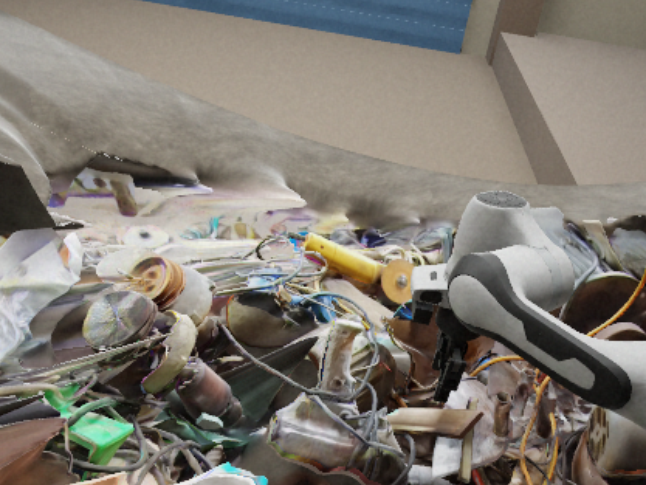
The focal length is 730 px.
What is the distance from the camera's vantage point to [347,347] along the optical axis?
46.87 inches

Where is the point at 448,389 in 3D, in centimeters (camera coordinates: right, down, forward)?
(18.6, 21.9, 108.5)

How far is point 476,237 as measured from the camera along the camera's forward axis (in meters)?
0.986

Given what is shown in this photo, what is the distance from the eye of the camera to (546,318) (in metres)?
0.843

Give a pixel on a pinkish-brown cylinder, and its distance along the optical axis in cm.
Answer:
(205, 399), 120.6 cm

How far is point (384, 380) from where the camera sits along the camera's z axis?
1.320 m

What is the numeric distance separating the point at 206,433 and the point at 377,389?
12.08 inches

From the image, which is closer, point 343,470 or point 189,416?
point 343,470

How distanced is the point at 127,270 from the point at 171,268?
8.0cm

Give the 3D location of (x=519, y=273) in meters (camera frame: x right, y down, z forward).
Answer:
(0.242, 0.038, 0.897)

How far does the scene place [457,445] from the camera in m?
1.221

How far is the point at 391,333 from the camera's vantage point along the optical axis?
1.296 m

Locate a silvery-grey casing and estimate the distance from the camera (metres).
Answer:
(350, 450), 1.151 metres

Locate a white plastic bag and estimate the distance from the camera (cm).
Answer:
[39,267], 121.4 cm

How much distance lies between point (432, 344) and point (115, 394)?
59.0 cm

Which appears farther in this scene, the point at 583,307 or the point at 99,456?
the point at 583,307

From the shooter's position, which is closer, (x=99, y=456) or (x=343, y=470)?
(x=99, y=456)

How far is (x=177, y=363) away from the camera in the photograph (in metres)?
1.115

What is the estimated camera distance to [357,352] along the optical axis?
127.8 cm

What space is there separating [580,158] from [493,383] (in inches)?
70.84
